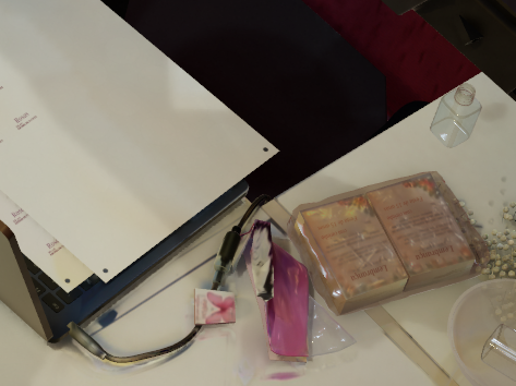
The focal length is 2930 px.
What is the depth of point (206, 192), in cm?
238.2
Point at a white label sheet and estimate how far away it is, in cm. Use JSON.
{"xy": [151, 141], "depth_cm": 240.6}
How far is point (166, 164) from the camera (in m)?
2.394
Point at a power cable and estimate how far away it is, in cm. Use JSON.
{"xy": [87, 341], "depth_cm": 227.6}
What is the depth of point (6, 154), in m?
2.373
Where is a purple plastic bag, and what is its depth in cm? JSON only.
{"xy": [286, 313], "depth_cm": 231.4}
